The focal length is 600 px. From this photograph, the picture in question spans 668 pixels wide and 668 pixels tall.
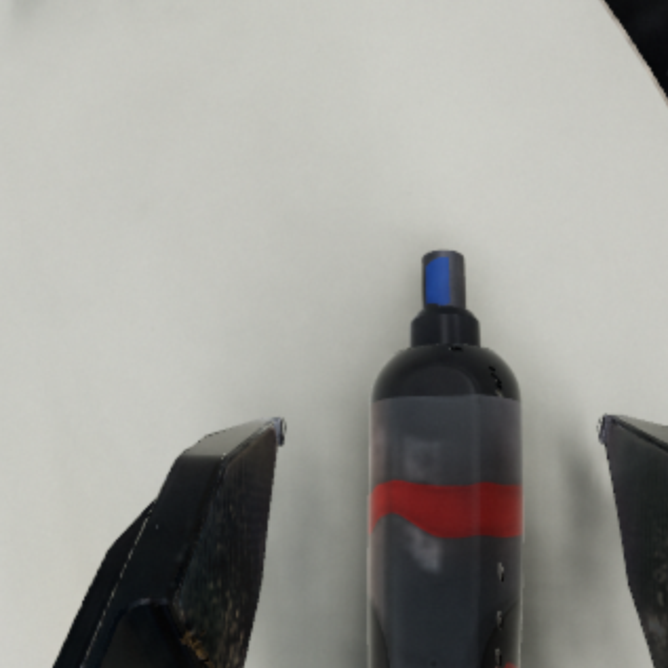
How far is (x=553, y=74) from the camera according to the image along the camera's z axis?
16.3 centimetres

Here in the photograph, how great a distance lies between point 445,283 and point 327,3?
131 mm

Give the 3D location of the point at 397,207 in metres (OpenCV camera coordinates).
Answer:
(0.018, -0.036, 0.166)

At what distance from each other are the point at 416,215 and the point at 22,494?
15.8 cm

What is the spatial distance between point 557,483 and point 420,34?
0.147m

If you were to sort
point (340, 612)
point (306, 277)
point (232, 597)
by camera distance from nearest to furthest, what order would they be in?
point (232, 597), point (340, 612), point (306, 277)

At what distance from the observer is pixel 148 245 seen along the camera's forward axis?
190 millimetres

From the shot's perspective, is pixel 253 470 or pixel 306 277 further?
pixel 306 277

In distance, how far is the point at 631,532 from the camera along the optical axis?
0.084 m

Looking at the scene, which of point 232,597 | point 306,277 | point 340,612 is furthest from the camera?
point 306,277

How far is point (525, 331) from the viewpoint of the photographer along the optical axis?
14.6 cm

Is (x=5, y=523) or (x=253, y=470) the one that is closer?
(x=253, y=470)

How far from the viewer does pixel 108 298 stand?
0.189 metres

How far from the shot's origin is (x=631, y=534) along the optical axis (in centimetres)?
8.4

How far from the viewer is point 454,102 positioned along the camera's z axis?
0.170 m

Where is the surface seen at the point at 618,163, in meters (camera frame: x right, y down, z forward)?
(0.079, -0.049, 0.150)

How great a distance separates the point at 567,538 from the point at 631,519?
0.161 feet

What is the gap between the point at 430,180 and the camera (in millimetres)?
165

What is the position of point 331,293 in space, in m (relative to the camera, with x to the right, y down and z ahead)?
(-0.001, -0.011, 0.165)

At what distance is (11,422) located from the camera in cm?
19.1

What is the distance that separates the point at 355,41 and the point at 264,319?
0.102 m

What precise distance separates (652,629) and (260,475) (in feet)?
0.215
